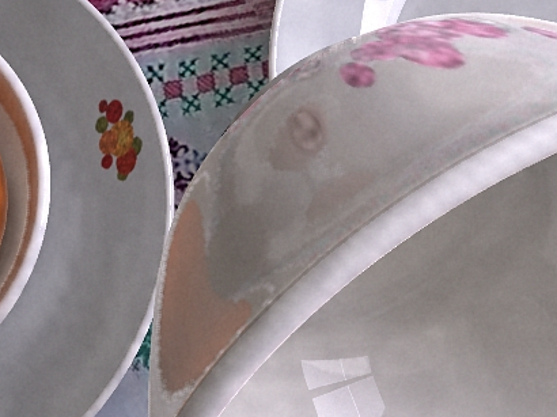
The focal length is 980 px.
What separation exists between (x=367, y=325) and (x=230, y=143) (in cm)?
6.4

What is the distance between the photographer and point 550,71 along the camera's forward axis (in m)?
0.10

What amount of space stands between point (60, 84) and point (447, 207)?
24.2 centimetres

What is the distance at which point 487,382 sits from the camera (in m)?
0.17

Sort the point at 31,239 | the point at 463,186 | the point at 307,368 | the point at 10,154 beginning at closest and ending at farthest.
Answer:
1. the point at 463,186
2. the point at 307,368
3. the point at 31,239
4. the point at 10,154

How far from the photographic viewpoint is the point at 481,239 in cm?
17.5

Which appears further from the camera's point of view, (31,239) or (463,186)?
(31,239)

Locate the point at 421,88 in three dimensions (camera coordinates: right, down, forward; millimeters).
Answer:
(15, -13, 105)

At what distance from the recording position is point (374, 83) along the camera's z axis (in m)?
0.11

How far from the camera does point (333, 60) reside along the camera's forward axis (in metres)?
0.12

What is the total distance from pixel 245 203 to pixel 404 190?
0.085 feet

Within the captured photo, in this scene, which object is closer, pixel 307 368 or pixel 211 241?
pixel 211 241

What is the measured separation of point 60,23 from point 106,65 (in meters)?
0.02

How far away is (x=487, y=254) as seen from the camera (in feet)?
0.58

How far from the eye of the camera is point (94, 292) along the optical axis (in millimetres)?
296

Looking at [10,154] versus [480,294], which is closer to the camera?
[480,294]

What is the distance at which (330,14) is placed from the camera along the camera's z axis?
0.986 feet

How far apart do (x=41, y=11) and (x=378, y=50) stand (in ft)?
0.68

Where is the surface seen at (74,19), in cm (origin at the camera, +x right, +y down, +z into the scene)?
(-6.2, -5.7, 29.6)

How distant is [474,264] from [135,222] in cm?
13.8

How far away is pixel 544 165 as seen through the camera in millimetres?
164

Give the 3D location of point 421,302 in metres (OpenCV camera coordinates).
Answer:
(0.026, 0.017, 0.178)

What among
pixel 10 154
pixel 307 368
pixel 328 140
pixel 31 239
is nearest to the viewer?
pixel 328 140
